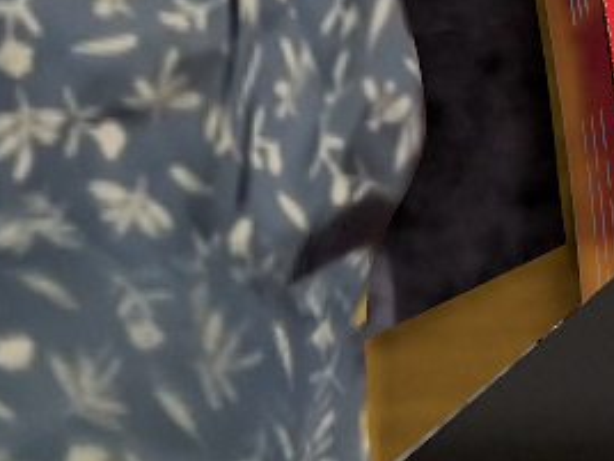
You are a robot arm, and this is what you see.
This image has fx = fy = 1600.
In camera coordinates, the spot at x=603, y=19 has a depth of two hundred eighty-one millimetres.
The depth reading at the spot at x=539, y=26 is three hundred thirty-one millimetres.
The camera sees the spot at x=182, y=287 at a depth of two hundred seventy-nine millimetres.
